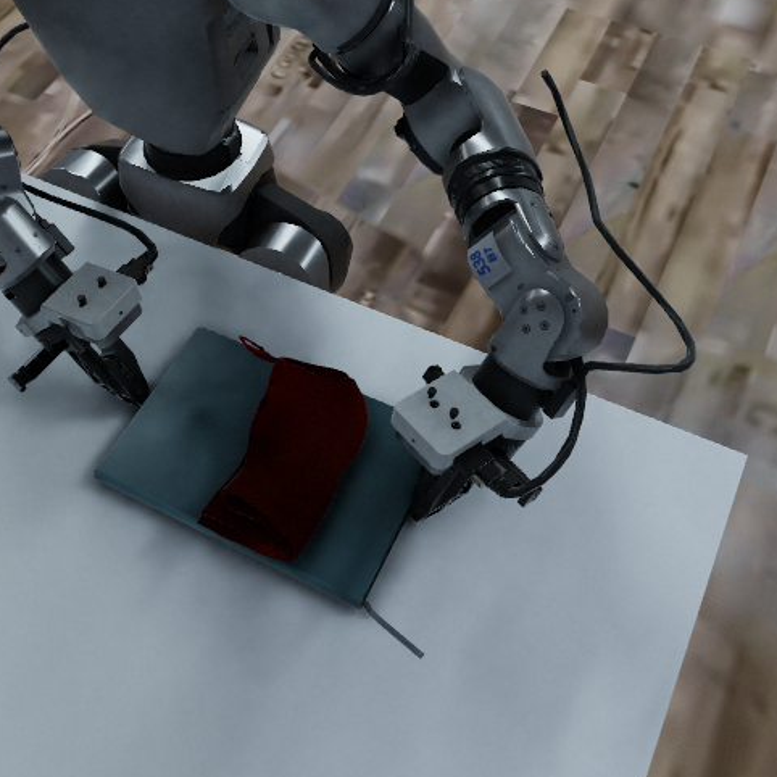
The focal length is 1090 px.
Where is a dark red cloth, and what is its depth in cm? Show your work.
Pixel: (315, 434)
Opposite edges: (263, 555), (307, 362)
Size in pixels = sqrt((307 - 263)^2 + (555 - 362)^2) = 198 px
Physical size: about 14.0 cm
Depth = focal length * physical size / size in pixels = 1090 * 14.0 / 198 = 77.1 cm
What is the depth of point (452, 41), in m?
2.245
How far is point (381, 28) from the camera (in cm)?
73.9
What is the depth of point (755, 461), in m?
1.622
